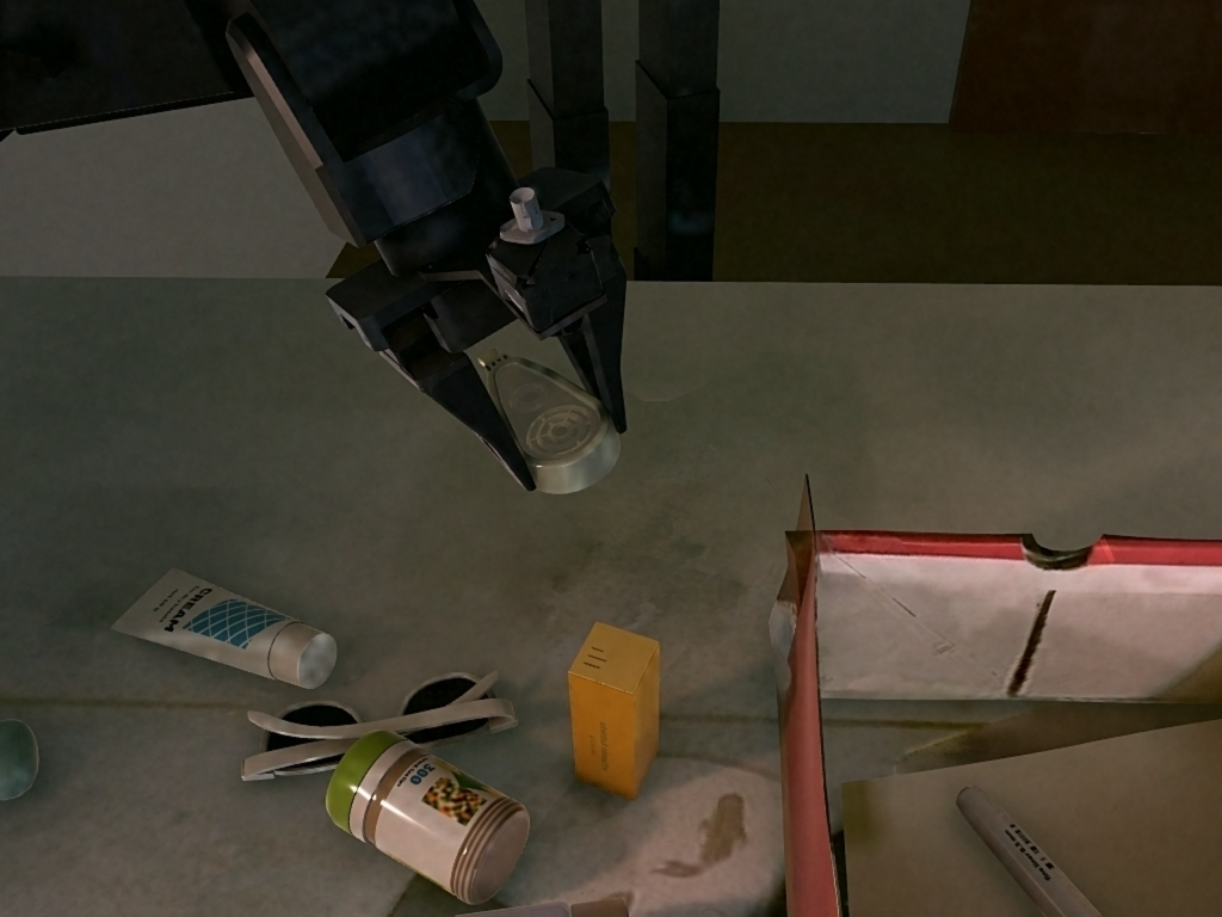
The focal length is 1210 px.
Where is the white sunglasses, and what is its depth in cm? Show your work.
Pixel: (434, 720)
Edge pixels: (260, 745), (505, 699)
Size in the image = sqrt((505 - 260)^2 + (745 - 699)^2) = 249 px
Real size: about 11.2 cm
Depth = focal length * real size / size in the image = 1210 * 11.2 / 249 = 54.4 cm
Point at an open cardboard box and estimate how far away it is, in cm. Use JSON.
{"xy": [869, 582], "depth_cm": 50.3}
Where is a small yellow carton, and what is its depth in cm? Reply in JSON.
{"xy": [631, 722], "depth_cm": 48.3}
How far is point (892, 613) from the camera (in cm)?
51.6
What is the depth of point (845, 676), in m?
0.546
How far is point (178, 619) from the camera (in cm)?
58.7
